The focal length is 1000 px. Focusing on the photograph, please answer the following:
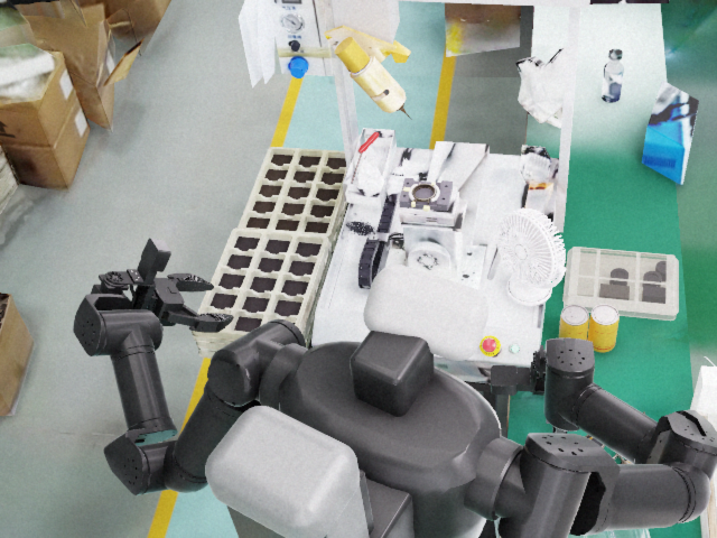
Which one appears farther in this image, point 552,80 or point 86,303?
point 552,80

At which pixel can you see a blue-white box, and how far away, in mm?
(670, 135), 2324 mm

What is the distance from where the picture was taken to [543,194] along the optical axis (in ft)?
7.08

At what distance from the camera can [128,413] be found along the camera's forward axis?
1.67 meters

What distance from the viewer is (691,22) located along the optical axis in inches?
110.51

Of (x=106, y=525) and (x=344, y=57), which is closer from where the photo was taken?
(x=344, y=57)

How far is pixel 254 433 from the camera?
110.3 centimetres

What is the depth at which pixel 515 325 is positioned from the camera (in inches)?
76.98

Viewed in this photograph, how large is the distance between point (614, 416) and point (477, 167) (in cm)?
83.2

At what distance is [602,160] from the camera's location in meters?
2.46

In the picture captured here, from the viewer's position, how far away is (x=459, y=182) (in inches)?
86.83

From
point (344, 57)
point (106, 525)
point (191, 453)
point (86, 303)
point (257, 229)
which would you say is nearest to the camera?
point (191, 453)

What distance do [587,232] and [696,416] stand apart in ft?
2.83

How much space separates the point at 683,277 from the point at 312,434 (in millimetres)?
1335

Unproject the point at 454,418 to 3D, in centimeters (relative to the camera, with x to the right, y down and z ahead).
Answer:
(12.2, 19.0, 127.1)

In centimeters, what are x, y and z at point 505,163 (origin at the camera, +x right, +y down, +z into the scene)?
(33.5, -24.1, 227.6)

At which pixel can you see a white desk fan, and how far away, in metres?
(527,249), 1.891 metres

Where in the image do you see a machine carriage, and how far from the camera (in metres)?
(440, 224), 1.871 metres

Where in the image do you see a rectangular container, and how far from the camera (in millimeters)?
[605, 271], 2121 millimeters

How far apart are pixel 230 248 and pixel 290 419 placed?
1141mm

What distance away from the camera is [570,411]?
1602mm
